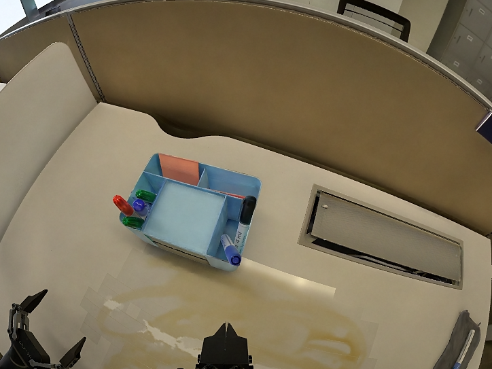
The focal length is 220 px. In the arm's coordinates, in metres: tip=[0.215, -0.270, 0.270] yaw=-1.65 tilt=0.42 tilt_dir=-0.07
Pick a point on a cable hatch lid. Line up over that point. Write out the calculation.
Cable hatch lid: at (380, 242)
Spot straight below the gripper: (229, 309)
Error right in the image ≈ 0.316 m
Error up in the image ≈ 0.100 m
Image right, in the arm's axes = (cos(yaw), sin(yaw)) = (cos(-1.65), sin(-1.65)) = (-0.079, -0.997)
Image up, in the arm's axes = (-sin(yaw), cos(yaw)) = (0.997, -0.079)
Move = error right × image right + error up × image up = 0.316 × (-0.079, -0.997) + 0.100 × (0.997, -0.079) = (0.075, -0.323) m
New position = tip + move = (0.215, -0.270) + (0.075, -0.323) = (0.290, -0.593) m
Distance to move = √(0.075² + (-0.323)²) = 0.332 m
Lined up before the move (within 0.02 m)? 0.332 ≥ 0.02, so no
